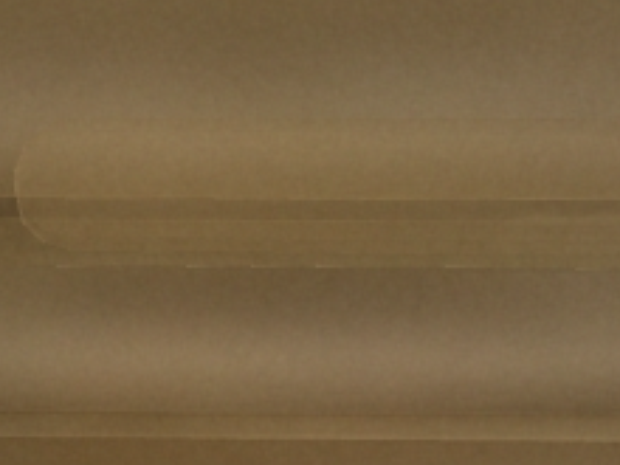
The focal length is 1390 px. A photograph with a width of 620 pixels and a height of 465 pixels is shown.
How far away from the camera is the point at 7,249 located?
0.161 m

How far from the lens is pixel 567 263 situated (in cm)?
16.9

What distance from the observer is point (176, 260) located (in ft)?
0.542

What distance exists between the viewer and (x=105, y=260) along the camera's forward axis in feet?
0.540

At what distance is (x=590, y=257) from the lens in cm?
16.8
